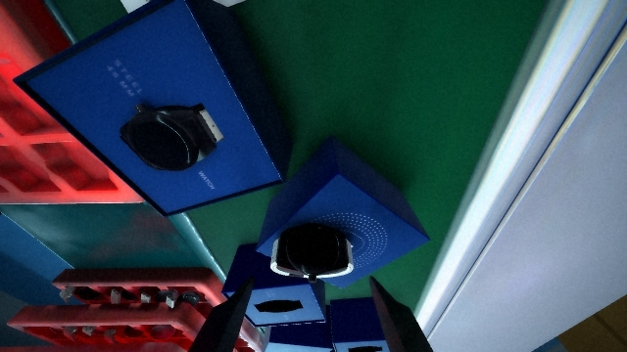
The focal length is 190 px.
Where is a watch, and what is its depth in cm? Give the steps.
Position in the image: (301, 255)
Endpoints: (272, 252), (351, 252)
Size in pixels = 351 − 272 = 79 px
Physical size ≈ 6.8 cm
Depth = focal length × physical size / size in pixels = 190 × 6.8 / 79 = 16.4 cm
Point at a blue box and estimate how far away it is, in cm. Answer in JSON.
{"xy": [179, 41], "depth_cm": 10.4}
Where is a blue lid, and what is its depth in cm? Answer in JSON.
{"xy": [362, 190], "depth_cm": 15.5}
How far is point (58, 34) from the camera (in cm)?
15.3
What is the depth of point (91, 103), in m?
0.122
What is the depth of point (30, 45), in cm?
14.0
